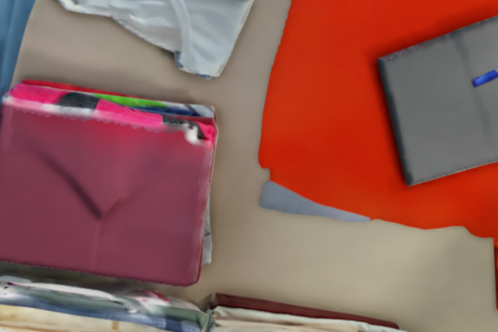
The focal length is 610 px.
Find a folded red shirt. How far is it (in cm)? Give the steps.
Location: (72, 148)
Edge pixels: (88, 274), (112, 102)
Span in pixels = √((112 - 88)² + (274 - 102)²) = 174 px
Real span ≈ 21.6 cm
Distance from the camera = focal length · real span / span in pixels = 610 · 21.6 / 174 = 75.7 cm
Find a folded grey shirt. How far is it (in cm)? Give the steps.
Location: (446, 107)
Edge pixels: (459, 28), (496, 162)
Span in pixels = √((496 - 459)² + (162 - 28)²) = 139 px
Real span ≈ 19.1 cm
Distance from the camera = focal length · real span / span in pixels = 610 · 19.1 / 139 = 83.8 cm
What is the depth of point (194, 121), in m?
0.747
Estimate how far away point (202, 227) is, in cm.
77.4
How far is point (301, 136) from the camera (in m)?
0.838
